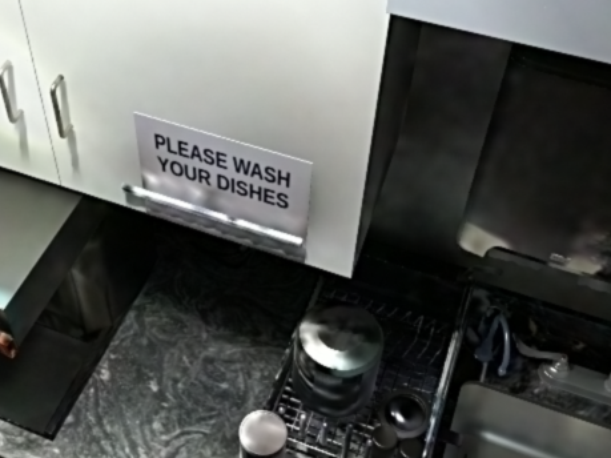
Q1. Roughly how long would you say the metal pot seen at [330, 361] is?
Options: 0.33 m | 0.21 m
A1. 0.21 m

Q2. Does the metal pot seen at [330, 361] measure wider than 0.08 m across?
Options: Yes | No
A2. Yes

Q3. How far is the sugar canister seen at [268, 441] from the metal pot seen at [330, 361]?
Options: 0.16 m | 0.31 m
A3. 0.16 m

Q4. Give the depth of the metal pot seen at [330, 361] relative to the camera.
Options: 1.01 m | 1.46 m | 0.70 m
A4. 1.46 m

